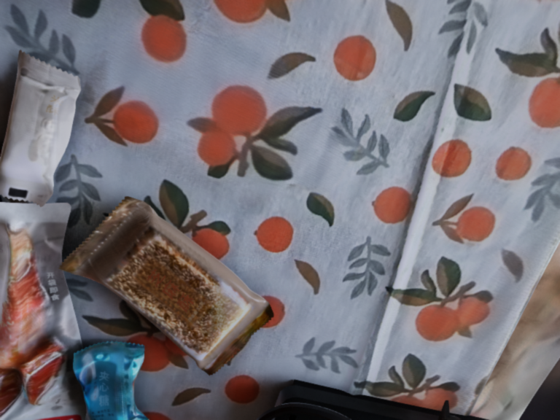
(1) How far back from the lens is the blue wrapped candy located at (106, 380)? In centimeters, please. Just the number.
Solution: 23.4
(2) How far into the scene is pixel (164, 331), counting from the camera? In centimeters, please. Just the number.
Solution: 21.6
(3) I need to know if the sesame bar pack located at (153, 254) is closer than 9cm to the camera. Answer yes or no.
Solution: No
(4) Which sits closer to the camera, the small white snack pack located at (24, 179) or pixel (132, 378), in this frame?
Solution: small white snack pack located at (24, 179)
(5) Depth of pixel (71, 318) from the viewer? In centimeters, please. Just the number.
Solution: 22.6
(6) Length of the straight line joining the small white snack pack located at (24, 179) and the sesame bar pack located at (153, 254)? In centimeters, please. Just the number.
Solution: 7.2
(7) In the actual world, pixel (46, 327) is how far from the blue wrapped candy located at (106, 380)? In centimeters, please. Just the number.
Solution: 4.7
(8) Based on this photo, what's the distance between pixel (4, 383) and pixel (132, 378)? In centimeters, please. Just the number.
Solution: 6.6
